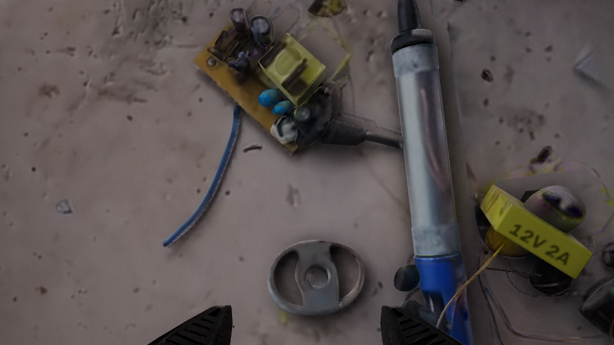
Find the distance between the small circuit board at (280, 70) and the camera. 17.8 cm.
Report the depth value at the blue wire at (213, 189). Close to 18.8 cm.
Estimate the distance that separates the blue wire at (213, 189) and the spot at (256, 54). Somewhere around 6.1 cm.
